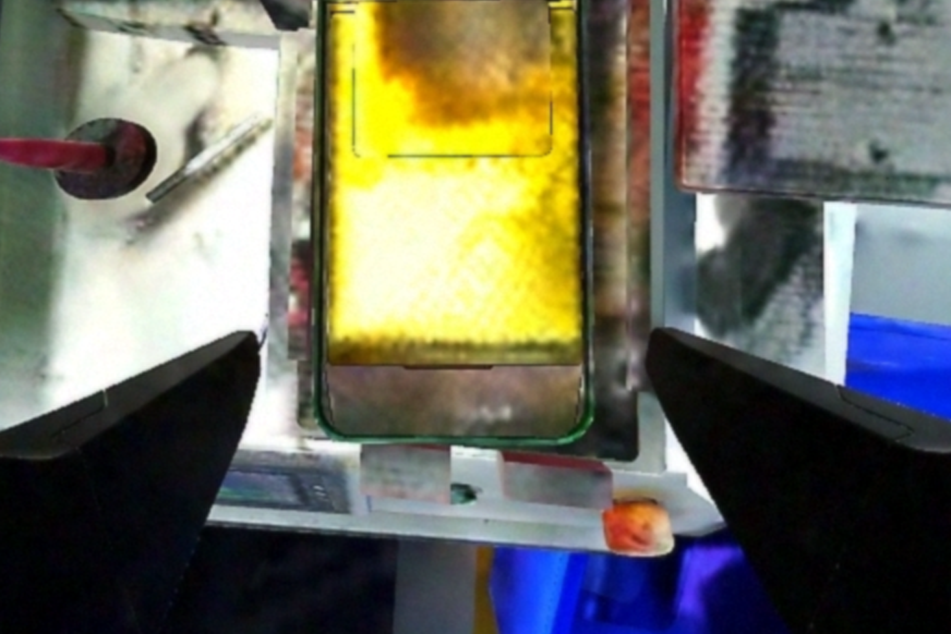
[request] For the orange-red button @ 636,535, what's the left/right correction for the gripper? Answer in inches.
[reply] right: 3.7 inches
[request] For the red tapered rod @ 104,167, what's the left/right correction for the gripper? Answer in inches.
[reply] left: 5.1 inches
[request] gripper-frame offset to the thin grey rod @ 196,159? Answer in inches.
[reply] left: 3.9 inches; up: 1.0 inches; forward: 4.5 inches
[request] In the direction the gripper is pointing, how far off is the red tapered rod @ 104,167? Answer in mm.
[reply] 103 millimeters
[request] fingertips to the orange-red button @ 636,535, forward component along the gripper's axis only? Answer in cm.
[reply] 7.4 centimeters
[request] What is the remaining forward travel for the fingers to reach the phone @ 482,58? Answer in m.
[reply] 0.041 meters
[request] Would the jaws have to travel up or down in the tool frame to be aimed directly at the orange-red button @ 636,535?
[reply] down
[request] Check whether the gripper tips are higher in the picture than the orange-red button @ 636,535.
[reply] yes
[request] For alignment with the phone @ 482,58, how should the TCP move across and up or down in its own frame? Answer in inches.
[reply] right: 0.3 inches; up: 2.4 inches
